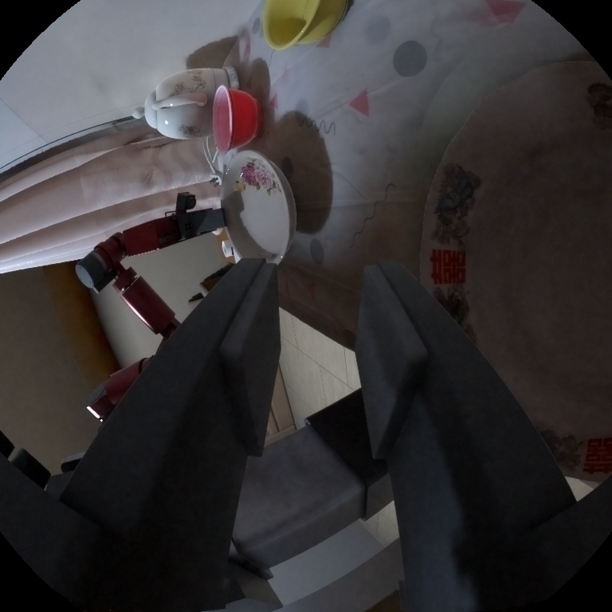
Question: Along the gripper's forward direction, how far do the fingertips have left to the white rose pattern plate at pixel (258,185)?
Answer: The white rose pattern plate at pixel (258,185) is 279 mm ahead.

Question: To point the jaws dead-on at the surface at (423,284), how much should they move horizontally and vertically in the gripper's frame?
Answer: The alignment correction needed for the surface at (423,284) in the gripper's frame is 64 mm right and 22 mm down.

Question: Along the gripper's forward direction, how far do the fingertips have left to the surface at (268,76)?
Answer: The surface at (268,76) is 325 mm ahead.

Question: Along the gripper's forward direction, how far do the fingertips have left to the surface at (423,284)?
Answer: The surface at (423,284) is 75 mm ahead.

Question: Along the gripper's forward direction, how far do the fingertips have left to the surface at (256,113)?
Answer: The surface at (256,113) is 341 mm ahead.

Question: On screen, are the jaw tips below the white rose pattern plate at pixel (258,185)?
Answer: Yep.

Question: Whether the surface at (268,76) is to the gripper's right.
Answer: Nope

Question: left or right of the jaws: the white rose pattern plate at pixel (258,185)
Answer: I'd say left.

